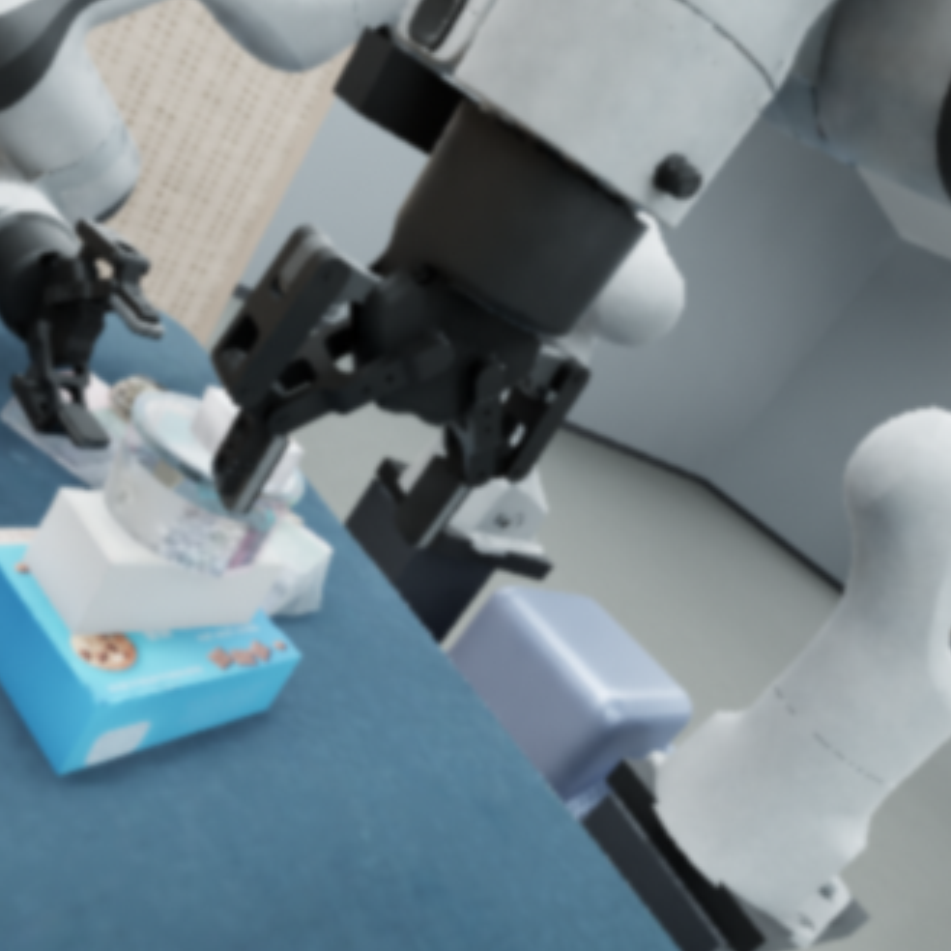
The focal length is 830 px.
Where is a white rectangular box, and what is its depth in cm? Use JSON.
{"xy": [73, 532], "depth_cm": 44.5}
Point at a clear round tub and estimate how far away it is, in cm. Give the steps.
Position in the image: (218, 549)
Edge pixels: (110, 471), (262, 553)
Size in pixels = sqrt((262 - 110)^2 + (553 - 471)^2) = 173 px
True size ≈ 9.6 cm
Depth = focal length * true size / size in pixels = 830 * 9.6 / 173 = 46.1 cm
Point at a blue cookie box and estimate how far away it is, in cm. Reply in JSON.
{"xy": [108, 706], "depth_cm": 41.6}
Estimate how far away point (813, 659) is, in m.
0.650
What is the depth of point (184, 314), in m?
1.691
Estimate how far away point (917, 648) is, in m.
0.589
